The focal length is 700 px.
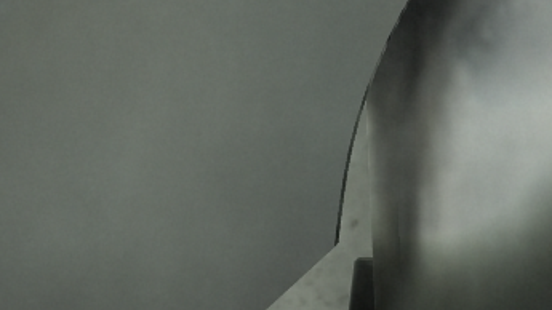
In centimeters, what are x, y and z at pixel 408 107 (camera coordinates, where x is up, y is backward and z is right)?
(0.8, -11.0, 2.1)

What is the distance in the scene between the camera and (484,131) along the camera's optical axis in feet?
0.345

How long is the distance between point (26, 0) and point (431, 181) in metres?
0.064

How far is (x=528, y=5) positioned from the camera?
0.334ft

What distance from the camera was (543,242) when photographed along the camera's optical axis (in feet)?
0.348

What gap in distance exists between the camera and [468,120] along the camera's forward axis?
0.346ft

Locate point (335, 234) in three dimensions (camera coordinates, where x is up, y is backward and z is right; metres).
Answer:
(-0.011, -0.094, 0.008)

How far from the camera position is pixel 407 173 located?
11.2 cm

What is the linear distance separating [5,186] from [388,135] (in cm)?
5.8

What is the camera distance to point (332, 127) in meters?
0.092

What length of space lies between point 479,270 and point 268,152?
0.041 metres

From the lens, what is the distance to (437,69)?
10.6 cm

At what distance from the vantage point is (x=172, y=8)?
0.094 meters

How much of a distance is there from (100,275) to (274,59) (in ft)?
0.127

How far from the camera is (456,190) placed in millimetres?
108

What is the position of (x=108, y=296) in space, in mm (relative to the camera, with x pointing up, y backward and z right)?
(-20, -101, -23)
